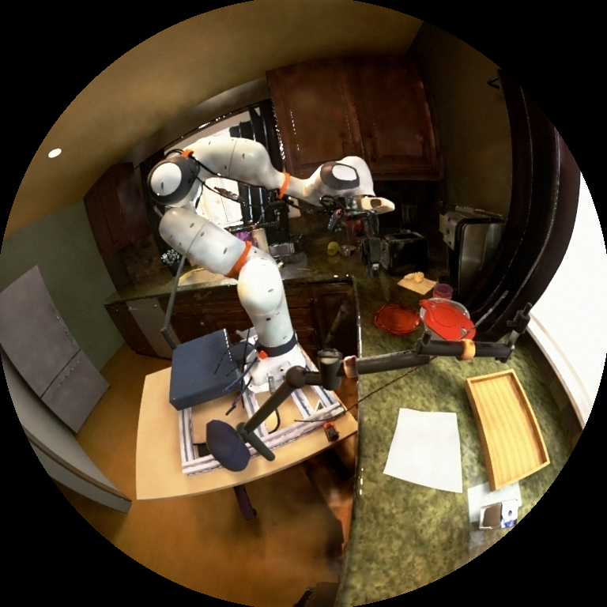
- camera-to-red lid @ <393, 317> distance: 28.8 inches
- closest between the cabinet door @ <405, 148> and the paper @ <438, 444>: the paper
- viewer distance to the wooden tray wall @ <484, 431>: 11.3 inches
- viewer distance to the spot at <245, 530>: 26.9 inches
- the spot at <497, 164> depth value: 17.2 inches
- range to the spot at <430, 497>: 9.3 inches
